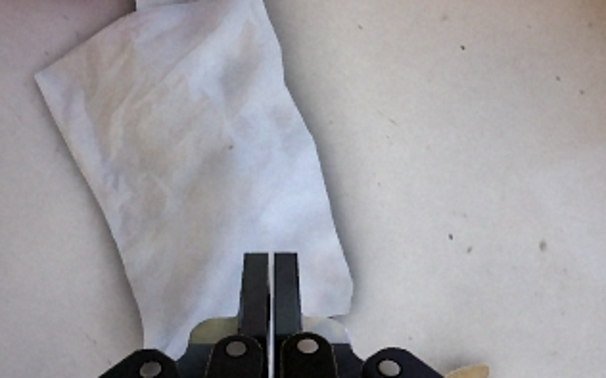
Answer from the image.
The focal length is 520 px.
**Calculate the distance from the spot at pixel (399,231) to the spot at pixel (420,290). Give it in cm. Number only.**
3.0

**Distance of the spot at pixel (420,290) from the lens? Give it in cm. Number only.**
24.7

**Compute the depth of the spot at pixel (127,336) in camera coordinates. Give it in cm. Number only.**
23.9

**I need to know: is the spot at pixel (277,177) nearer the camera than the spot at pixel (399,231) is? Return a boolean.**
True

**the spot at pixel (233,261) vs the spot at pixel (359,4), which is further away**
spot at pixel (359,4)

**Please tell me the depth of the spot at pixel (169,267) as seen from the camera. Give it in cm. Number only.**
21.9

**For the log: distance between the spot at pixel (359,4) and the spot at pixel (127,336)? Give it in cm. Number only.**
19.4

**I want to know how far the spot at pixel (277,177) is from the spot at pixel (233,261). Give it in cm. Number only.**
3.9

